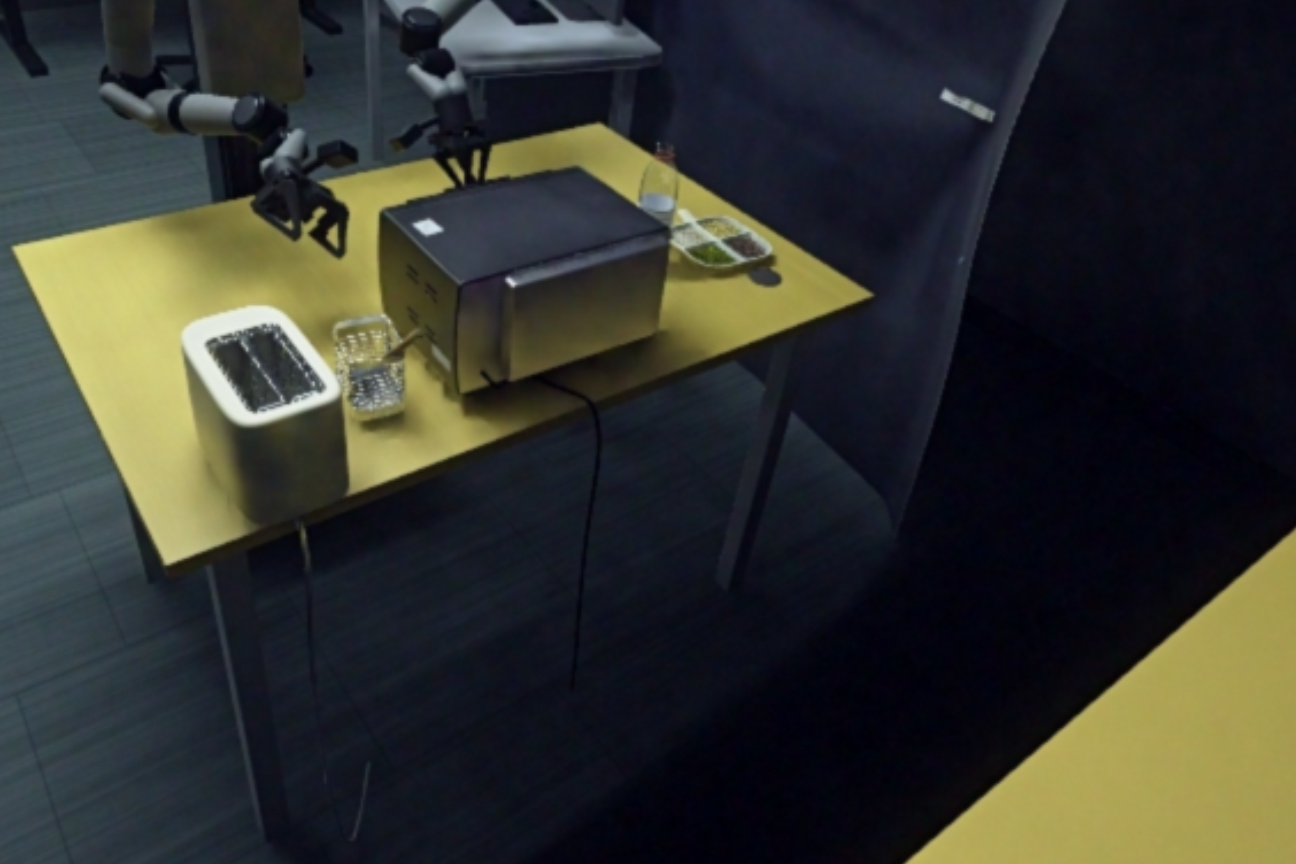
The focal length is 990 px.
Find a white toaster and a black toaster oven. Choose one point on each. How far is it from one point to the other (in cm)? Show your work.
White toaster: at (253, 364), depth ~ 116.1 cm
Black toaster oven: at (541, 240), depth ~ 134.3 cm
Offset in the image plane ~ 37.6 cm
Depth offset = 134.3 - 116.1 = 18.2 cm
Distance = sqrt(offset in the image plane**2 + depth offset**2) = sqrt(37.6**2 + 18.2**2) = 41.8 cm
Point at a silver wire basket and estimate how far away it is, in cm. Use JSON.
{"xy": [366, 398], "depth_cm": 128.8}
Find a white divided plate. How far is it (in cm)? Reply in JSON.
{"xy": [683, 212], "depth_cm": 181.4}
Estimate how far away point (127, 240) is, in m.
1.640
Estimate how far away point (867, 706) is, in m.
1.908
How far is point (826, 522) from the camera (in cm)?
230.1
